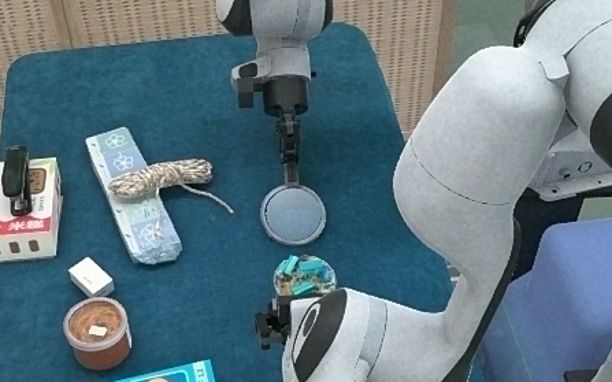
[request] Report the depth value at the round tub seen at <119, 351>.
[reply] 1.29 m
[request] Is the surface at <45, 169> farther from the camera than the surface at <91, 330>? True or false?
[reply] true
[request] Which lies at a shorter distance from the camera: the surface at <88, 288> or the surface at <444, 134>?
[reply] the surface at <444, 134>
